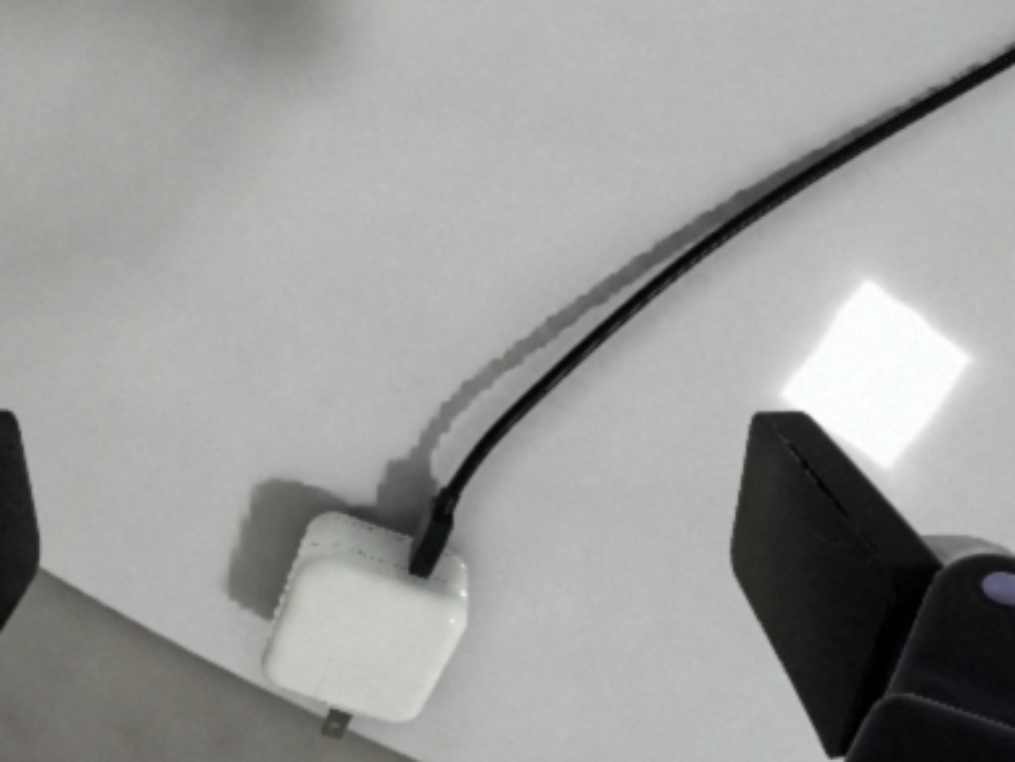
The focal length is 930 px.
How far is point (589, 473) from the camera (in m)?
0.23
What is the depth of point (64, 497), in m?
0.24
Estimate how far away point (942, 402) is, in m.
0.22
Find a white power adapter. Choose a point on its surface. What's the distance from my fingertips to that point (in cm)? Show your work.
Where the fingertips would meet: at (380, 439), depth ≈ 11.9 cm
White power adapter: at (322, 623), depth ≈ 22.0 cm
Ahead = object depth - fingertip depth = 22.0 - 11.9 = 10.1 cm
Right of the fingertips ≈ -1.7 cm
Down from the fingertips ≈ 6.1 cm
Distance = sqrt(ahead^2 + right^2 + down^2) = sqrt(10.1^2 + (-1.7)^2 + 6.1^2) = 11.9 cm
